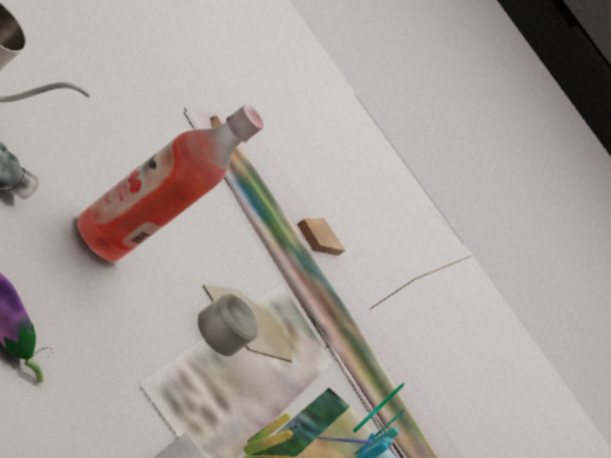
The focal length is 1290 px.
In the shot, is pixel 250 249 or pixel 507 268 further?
pixel 507 268

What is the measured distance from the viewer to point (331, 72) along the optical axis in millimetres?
2284

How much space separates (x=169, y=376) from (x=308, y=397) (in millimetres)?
259

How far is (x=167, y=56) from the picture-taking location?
1754 millimetres

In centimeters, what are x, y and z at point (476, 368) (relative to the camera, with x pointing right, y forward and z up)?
(26.6, 200.0, -21.6)

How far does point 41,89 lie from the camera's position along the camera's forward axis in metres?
1.292

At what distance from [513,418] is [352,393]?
485 millimetres

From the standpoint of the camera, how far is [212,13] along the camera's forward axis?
6.506ft

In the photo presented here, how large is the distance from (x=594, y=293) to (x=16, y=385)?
1966mm

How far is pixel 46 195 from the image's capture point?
1313 millimetres

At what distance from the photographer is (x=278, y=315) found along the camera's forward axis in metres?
1.562

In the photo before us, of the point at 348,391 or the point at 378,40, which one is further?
the point at 378,40

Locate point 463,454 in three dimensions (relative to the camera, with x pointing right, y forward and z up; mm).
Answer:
(216, 1767, -308)

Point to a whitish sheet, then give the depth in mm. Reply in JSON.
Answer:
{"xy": [240, 393], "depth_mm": 1384}

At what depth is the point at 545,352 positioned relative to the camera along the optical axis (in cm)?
232.3

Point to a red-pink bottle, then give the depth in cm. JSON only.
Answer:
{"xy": [187, 171], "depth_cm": 125.8}

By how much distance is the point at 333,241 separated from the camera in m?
1.796

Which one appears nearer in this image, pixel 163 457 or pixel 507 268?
pixel 163 457

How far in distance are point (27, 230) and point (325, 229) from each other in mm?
625
